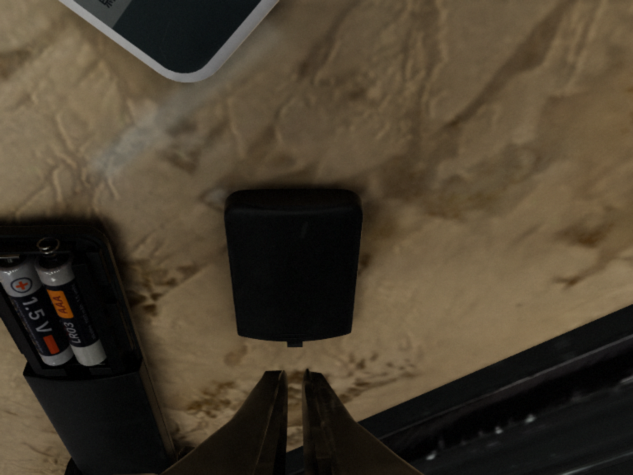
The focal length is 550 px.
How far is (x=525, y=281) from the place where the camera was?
177 millimetres

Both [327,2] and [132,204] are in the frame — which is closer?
[327,2]

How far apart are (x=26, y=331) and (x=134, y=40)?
0.11 m

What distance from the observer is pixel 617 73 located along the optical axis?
12.9cm

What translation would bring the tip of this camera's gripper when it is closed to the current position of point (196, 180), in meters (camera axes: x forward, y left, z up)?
(0.005, 0.025, 0.049)

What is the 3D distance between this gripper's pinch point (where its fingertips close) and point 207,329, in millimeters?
56

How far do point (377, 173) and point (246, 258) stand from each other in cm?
4.4

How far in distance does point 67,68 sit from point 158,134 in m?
0.02

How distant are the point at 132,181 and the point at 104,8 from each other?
55 millimetres

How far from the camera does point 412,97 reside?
0.430ft

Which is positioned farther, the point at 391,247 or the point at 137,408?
the point at 137,408

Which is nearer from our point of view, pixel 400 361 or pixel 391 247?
pixel 391 247

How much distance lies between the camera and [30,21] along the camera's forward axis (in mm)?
115

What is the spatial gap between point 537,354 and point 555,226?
8.5 cm

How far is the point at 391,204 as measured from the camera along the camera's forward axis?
0.15 metres

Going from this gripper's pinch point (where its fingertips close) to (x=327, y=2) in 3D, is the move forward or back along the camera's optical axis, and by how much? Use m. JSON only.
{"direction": "back", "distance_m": 0.025}

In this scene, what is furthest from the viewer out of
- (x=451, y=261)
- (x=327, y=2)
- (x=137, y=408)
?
(x=137, y=408)

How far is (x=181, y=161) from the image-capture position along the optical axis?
0.461 ft

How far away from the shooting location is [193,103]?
13.0 cm

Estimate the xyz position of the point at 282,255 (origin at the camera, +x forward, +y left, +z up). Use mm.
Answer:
(152, 10, -5)

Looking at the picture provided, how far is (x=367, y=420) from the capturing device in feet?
0.84

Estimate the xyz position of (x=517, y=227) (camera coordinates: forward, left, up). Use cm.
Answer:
(16.1, -5.9, 0.3)

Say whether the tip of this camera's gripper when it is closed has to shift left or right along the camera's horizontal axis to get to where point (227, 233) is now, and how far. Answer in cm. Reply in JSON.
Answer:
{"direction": "left", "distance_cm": 1.8}

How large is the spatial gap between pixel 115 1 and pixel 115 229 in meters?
0.07

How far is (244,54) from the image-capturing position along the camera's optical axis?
122 millimetres

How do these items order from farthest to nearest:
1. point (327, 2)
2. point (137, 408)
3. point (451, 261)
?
1. point (137, 408)
2. point (451, 261)
3. point (327, 2)

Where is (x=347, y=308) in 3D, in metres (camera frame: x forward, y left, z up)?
(0.172, -0.010, -0.022)
